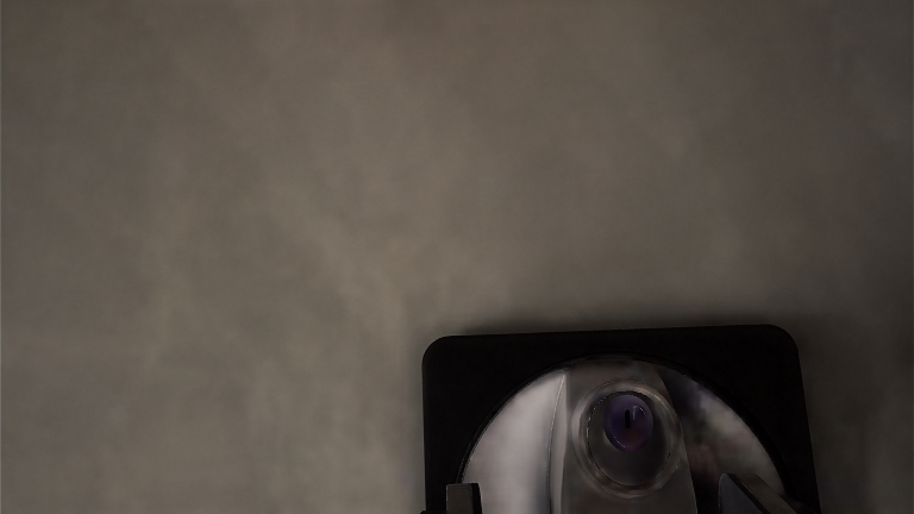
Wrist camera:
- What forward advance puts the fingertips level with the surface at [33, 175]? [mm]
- 43 millimeters or so.
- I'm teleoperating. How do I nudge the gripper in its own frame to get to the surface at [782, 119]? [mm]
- 53 millimeters to the right, 84 millimeters up and 41 millimeters forward.
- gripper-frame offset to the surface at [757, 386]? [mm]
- 39 millimeters to the right, 23 millimeters up and 14 millimeters forward in the gripper frame.
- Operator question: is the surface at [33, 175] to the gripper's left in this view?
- yes
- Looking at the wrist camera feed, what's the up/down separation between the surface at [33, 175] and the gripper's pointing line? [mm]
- Jog 70 millimeters up.
